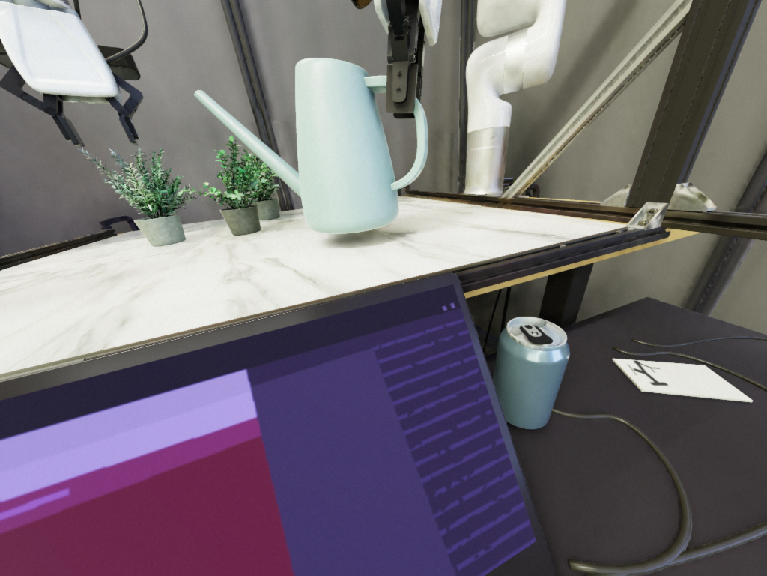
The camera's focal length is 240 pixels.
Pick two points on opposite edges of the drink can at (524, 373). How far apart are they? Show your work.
Physical span: about 12.7 cm
Opposite edges: (509, 422), (543, 319)
Apparent span = sqrt((543 - 509)^2 + (422 - 319)^2) = 108 px
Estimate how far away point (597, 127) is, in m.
0.694
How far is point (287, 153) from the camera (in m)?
0.825
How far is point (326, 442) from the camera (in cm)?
15.3
